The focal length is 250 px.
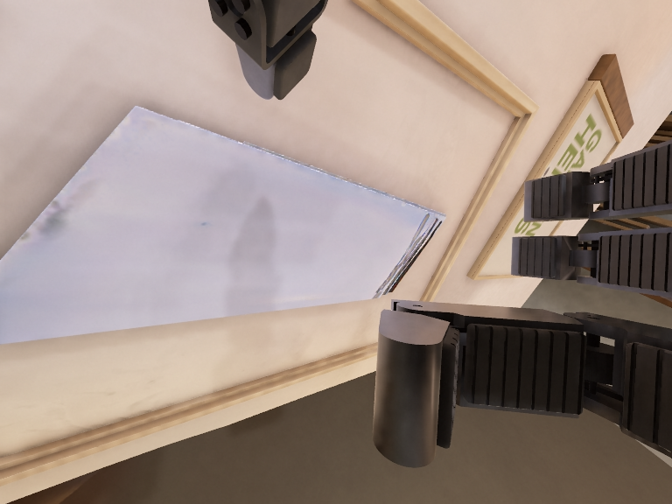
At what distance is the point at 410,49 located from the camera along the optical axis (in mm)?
200

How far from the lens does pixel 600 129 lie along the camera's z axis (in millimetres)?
428

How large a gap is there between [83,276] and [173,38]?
0.473 feet

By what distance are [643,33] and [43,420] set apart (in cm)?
84.8

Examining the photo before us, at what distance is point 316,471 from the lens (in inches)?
30.96

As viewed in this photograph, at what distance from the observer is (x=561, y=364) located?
0.205ft

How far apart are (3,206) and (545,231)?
0.772 m

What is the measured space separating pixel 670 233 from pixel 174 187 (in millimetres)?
222

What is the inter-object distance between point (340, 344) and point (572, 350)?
1.111 feet

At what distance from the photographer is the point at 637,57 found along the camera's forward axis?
389mm

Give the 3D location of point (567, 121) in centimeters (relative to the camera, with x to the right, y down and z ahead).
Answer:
(34.2, -19.3, 36.4)

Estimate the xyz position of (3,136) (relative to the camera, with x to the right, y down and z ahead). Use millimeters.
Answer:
(-162, -56, 120)

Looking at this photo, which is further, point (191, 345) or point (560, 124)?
point (560, 124)

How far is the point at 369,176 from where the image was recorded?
243 millimetres

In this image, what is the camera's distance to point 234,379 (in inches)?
11.60

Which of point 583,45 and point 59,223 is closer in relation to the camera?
point 59,223

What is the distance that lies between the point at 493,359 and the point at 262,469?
0.971 metres

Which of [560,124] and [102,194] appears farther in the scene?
[560,124]

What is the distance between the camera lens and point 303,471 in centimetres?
77.6

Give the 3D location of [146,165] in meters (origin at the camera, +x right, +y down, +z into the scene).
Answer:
(-0.103, -0.047, 0.134)

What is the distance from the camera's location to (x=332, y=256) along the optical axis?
240mm

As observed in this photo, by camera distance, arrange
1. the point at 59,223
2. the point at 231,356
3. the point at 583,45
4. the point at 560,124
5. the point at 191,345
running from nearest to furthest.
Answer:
the point at 59,223 → the point at 191,345 → the point at 231,356 → the point at 583,45 → the point at 560,124

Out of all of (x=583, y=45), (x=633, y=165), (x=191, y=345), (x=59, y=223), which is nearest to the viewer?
(x=633, y=165)
